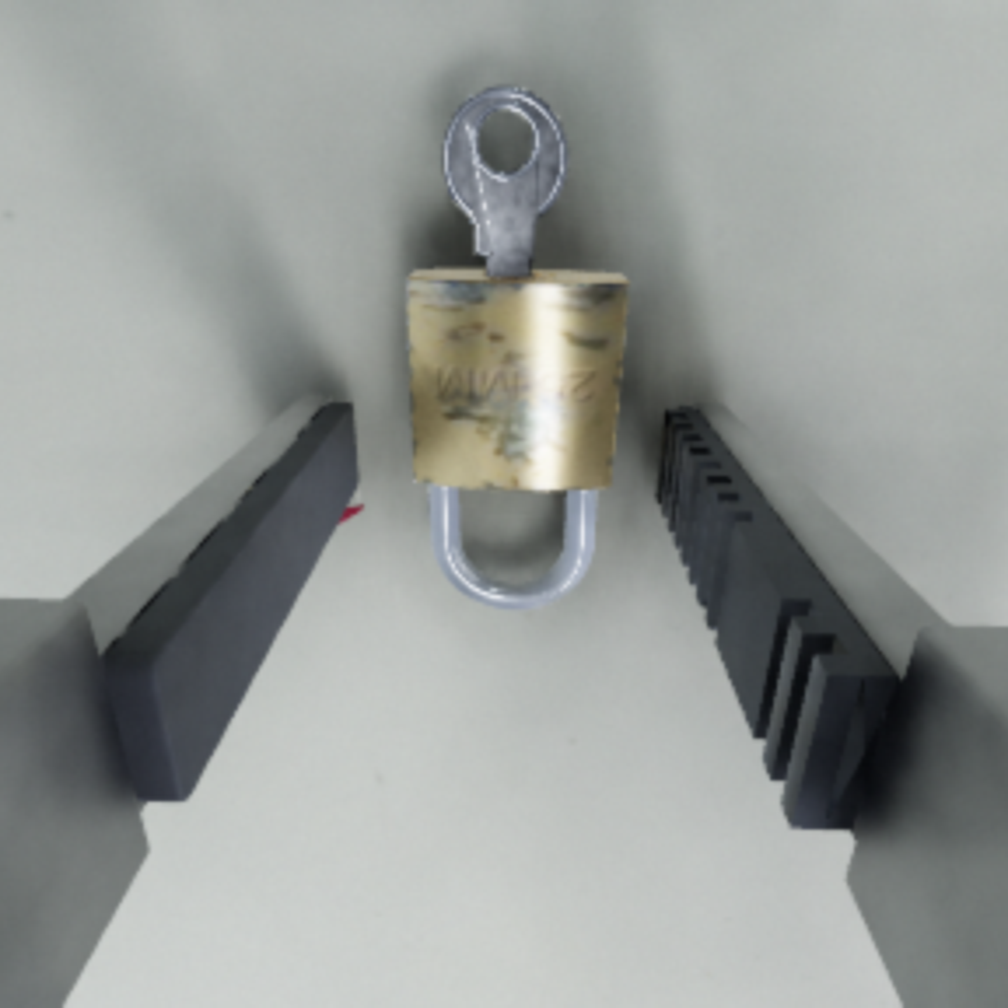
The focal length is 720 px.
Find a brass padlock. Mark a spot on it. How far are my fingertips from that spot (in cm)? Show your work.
Where the fingertips would meet: at (509, 446), depth: about 9.3 cm
Brass padlock: at (495, 407), depth: about 8.0 cm
Forward = object depth - fingertip depth = 8.0 - 9.3 = -1.3 cm
Right of the fingertips: about -0.2 cm
Down from the fingertips: about -0.3 cm
Distance = sqrt(forward^2 + right^2 + down^2) = sqrt((-1.3)^2 + (-0.2)^2 + (-0.3)^2) = 1.3 cm
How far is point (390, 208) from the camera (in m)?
0.082
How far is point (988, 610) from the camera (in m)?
0.099
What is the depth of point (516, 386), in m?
0.079
